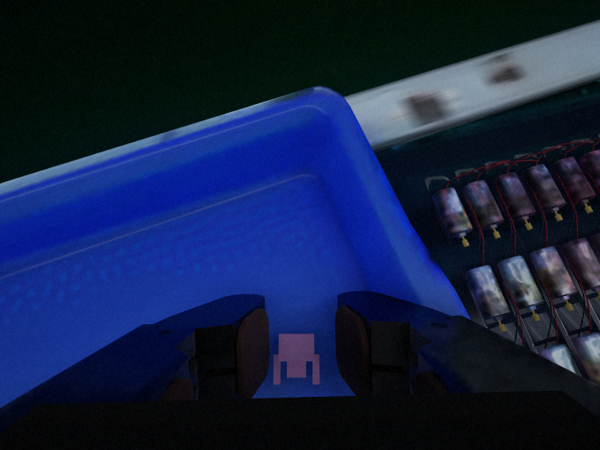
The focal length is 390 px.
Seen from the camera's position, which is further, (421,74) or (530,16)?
(530,16)

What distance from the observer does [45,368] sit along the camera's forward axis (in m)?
0.191

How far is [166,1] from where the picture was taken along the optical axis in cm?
28.5

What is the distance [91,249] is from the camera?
8.33 inches

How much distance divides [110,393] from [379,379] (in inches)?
3.44

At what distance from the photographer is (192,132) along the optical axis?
185 mm

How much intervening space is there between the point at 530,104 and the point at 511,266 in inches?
5.16

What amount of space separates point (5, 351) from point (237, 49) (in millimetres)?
222

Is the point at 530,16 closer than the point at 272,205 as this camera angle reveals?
No

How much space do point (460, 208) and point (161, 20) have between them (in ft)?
0.784

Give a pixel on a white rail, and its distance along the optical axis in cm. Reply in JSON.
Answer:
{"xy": [472, 91], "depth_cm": 25.3}

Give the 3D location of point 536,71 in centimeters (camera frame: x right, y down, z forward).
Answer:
(15.5, -10.1, 25.9)

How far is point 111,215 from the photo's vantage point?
0.661 feet

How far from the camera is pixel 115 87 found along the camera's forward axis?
0.257 metres

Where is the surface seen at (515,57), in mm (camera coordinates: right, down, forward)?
(144, -112, 263)

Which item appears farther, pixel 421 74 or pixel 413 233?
pixel 421 74

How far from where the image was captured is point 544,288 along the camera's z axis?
0.180m

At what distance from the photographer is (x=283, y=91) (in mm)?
257

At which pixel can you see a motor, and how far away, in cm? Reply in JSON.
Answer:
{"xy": [582, 248], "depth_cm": 18.4}

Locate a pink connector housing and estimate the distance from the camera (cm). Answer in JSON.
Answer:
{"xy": [300, 350], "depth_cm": 18.0}
